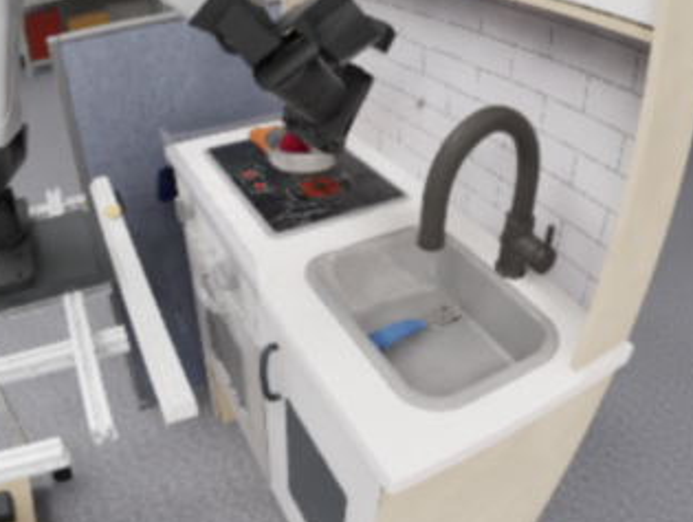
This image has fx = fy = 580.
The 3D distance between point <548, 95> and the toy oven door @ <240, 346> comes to 50.1 cm.
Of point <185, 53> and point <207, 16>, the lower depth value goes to point <207, 16>.
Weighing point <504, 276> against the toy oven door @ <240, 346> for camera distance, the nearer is point <504, 276>.
